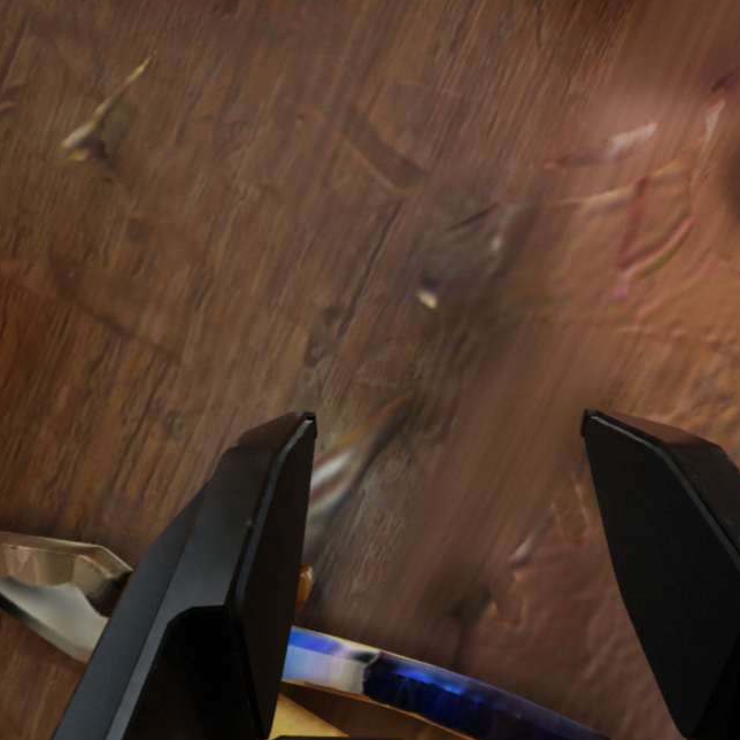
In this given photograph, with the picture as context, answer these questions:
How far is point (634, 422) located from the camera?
0.092m

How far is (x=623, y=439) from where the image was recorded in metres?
0.088

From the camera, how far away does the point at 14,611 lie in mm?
169

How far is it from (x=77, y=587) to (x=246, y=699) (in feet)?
0.412

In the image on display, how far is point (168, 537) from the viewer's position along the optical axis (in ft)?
0.244

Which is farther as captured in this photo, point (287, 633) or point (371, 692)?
point (371, 692)

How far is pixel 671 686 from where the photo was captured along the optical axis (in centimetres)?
7.2

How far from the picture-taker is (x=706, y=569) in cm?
6.5

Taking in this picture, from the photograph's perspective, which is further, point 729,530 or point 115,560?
point 115,560

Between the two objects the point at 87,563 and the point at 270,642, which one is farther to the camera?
the point at 87,563

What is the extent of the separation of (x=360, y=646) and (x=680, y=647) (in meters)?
0.115

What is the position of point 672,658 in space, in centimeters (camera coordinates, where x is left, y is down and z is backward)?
(-3.9, 3.7, -7.2)

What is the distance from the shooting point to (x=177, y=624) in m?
0.057

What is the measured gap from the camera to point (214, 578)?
0.198ft

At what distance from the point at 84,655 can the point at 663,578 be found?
162mm

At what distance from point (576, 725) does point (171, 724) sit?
0.480 ft

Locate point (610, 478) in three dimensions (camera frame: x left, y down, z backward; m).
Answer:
(-0.039, 0.018, -0.093)
